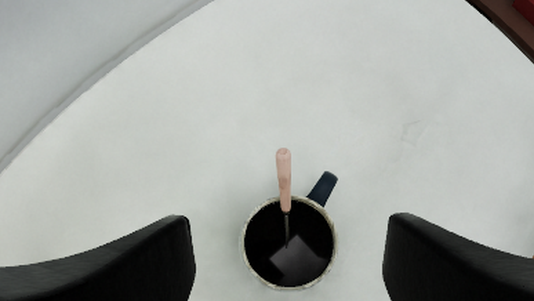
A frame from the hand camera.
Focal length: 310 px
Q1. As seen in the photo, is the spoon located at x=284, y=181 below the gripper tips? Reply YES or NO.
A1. NO

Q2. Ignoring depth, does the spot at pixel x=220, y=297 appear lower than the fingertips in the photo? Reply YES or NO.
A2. YES

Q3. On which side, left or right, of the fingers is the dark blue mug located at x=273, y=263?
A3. left

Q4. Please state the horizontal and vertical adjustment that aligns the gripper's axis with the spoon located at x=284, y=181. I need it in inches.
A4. left: 0.1, then down: 1.0

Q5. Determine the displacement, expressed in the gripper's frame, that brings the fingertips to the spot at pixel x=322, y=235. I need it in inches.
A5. right: 1.2, then down: 3.6, then forward: 6.6

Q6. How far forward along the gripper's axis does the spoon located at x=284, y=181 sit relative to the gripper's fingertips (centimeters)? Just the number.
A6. 13.0

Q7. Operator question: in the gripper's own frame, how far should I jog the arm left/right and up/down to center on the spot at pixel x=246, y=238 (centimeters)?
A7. left: 3.9, then down: 9.3

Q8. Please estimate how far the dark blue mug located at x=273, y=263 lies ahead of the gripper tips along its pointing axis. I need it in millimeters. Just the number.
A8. 153

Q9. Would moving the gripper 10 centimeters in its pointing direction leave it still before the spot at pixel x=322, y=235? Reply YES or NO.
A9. YES

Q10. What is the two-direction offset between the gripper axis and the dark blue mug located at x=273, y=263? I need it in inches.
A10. left: 0.5, then down: 4.4

